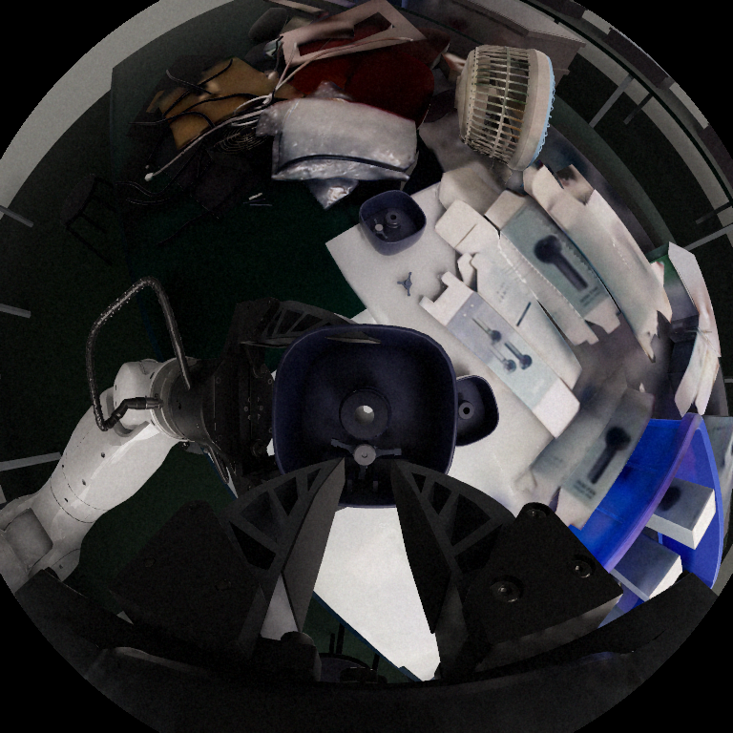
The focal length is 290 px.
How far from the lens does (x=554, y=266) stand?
348mm

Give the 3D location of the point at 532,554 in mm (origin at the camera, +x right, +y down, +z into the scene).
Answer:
(29, 33, 38)

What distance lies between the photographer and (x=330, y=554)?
1.275 ft

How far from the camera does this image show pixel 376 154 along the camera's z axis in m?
0.34

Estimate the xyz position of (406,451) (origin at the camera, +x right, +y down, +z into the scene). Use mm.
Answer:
(23, 50, 164)

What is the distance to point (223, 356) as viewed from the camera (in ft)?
0.59

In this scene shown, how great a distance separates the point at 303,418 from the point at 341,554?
1.127 feet

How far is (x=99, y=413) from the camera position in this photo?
0.466 feet

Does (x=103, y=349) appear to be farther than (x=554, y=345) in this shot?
Yes

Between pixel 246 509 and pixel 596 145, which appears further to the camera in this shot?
pixel 596 145

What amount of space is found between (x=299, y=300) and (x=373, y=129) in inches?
11.60

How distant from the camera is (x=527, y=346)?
1.246 ft

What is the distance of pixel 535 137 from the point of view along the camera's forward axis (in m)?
0.27

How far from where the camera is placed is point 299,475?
88 millimetres

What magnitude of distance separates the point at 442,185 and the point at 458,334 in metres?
0.26

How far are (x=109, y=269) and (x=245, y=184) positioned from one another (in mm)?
1554

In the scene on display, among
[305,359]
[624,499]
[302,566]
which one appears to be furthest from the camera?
[624,499]
